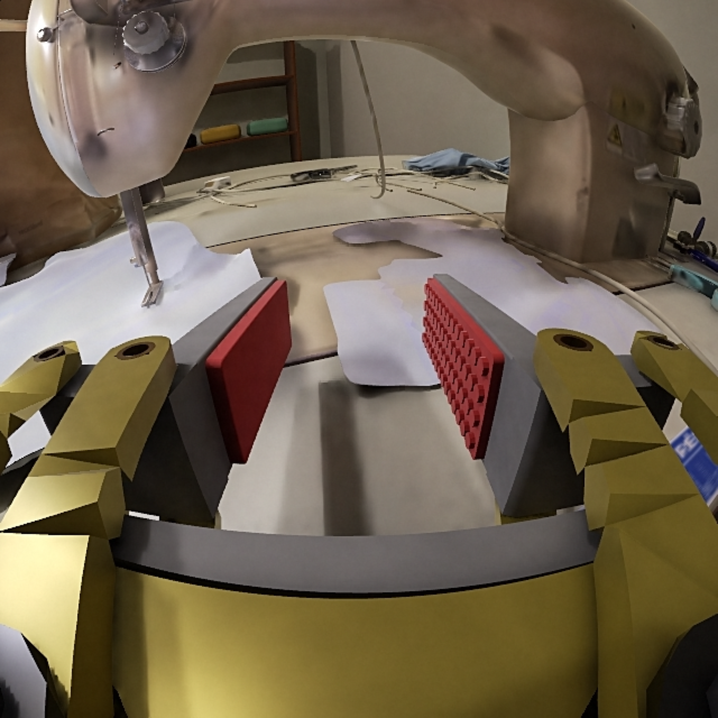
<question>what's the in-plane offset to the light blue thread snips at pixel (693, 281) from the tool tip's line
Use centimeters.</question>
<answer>Right 26.7 cm, up 0.9 cm</answer>
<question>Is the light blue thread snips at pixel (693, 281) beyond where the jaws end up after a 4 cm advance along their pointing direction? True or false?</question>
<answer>True</answer>
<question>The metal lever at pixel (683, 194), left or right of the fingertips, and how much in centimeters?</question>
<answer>Right 28.7 cm</answer>
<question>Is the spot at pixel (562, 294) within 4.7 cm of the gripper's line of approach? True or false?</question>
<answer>False</answer>
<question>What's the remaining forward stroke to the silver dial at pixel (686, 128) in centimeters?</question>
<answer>10.0 cm</answer>
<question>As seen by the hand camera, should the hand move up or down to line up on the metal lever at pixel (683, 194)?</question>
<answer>Up</answer>
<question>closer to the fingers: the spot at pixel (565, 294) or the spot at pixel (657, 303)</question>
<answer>The spot at pixel (565, 294)</answer>
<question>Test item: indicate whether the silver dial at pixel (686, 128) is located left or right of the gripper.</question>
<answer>Right</answer>
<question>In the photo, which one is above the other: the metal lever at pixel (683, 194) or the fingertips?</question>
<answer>The metal lever at pixel (683, 194)</answer>
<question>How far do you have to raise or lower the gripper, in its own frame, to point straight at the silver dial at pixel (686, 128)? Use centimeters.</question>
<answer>Up 12.9 cm</answer>
